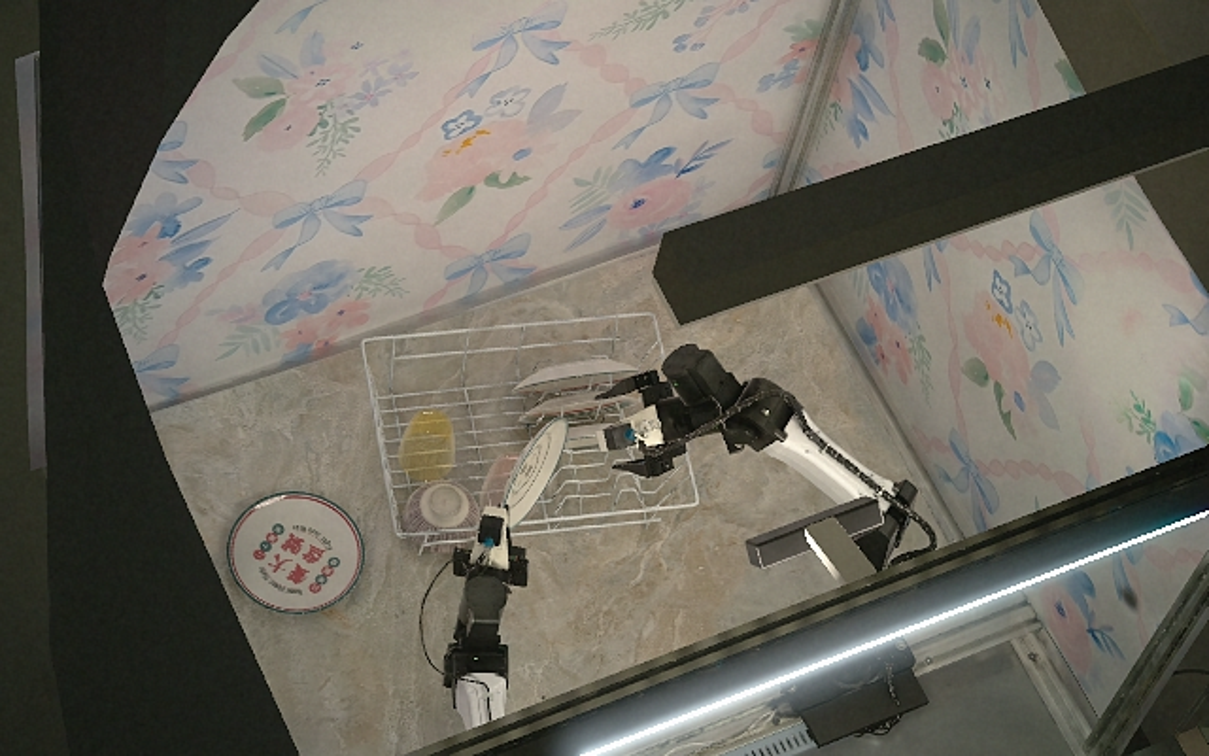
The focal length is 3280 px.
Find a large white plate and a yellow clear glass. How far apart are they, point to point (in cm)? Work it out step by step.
Large white plate: at (271, 552), depth: about 470.8 cm
Yellow clear glass: at (435, 450), depth: about 471.7 cm
Difference in the image plane: about 27.7 cm
Depth difference = 471.7 - 470.8 = 0.9 cm
Total distance = sqrt(difference in the image plane^2 + depth difference^2) = sqrt(27.7^2 + 0.9^2) = 27.7 cm
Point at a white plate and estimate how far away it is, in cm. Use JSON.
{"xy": [546, 445], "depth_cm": 454.7}
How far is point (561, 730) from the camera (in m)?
3.620
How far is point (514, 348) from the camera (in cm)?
487.0
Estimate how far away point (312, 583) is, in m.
4.692
